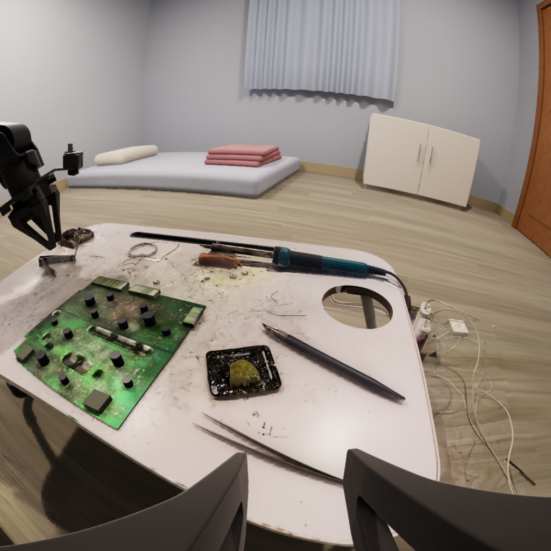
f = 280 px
Question: Judging from the image, how far is the spot at pixel (12,283) from the soldering iron at (295,259)?
Answer: ~44.1 cm.

Question: What distance separates the tweezers at (312,470) from the camera?
Answer: ~14.6 cm.

Question: Depth of the spot at pixel (245,216) from the viewer?
Answer: ~130.5 cm.

Question: Checking: how far is the soldering iron at (295,259) from my camera right now?
Answer: ~36.4 cm.

Question: Can you tell how far the black rosin tray at (235,373) is from the camera?
Answer: ~20.6 cm.

Question: For this image, determine the depth of the green circuit board at (93,327).
Answer: ~24.2 cm.

